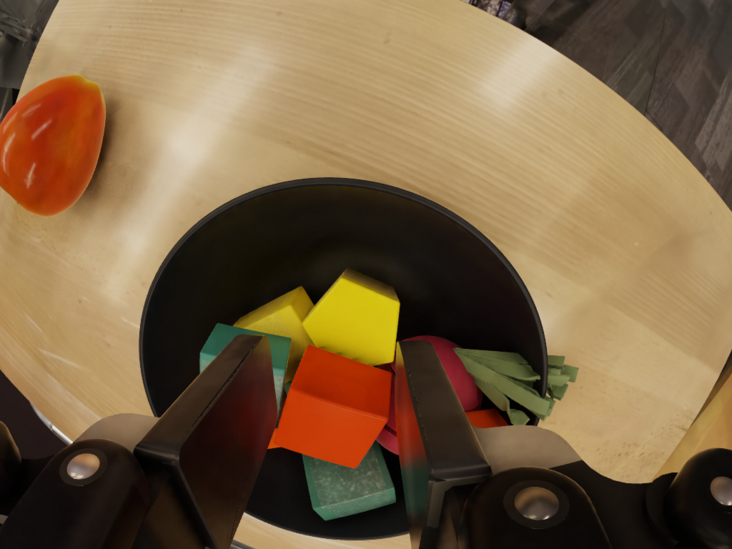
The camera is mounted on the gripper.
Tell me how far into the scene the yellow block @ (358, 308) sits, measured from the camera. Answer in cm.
Around 13.2 cm.

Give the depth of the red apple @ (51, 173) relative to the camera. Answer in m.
0.115 m from the camera.

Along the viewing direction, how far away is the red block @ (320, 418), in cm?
The red block @ (320, 418) sits about 11.0 cm away.

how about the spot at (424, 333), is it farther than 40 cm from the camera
No.

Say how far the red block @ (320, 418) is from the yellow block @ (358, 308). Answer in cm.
Roughly 4.5 cm.

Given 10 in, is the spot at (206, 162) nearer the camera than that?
Yes.

